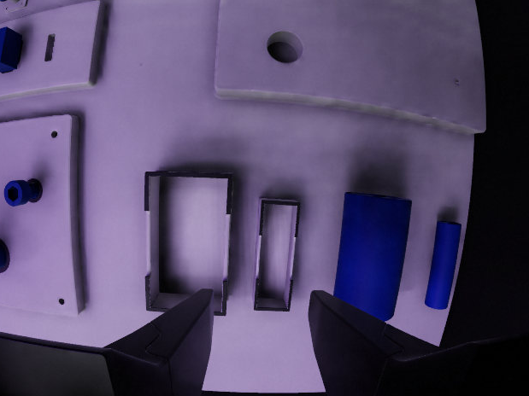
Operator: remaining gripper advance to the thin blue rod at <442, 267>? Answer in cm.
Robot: 4.6 centimeters
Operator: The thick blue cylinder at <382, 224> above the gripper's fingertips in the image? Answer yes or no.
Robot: yes
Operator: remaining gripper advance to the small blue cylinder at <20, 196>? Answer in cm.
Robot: 3.3 centimeters
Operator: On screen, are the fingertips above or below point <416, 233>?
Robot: below
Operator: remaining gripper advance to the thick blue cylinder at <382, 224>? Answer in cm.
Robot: 2.9 centimeters
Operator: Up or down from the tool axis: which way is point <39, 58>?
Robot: up
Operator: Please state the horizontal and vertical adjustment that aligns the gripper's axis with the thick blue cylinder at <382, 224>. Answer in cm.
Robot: right 5.3 centimeters and up 2.1 centimeters
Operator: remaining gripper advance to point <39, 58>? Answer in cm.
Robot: 5.9 centimeters
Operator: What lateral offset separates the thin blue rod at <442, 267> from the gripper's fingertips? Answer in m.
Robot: right 0.104 meters
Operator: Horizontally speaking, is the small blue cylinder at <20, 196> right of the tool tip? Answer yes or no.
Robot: no
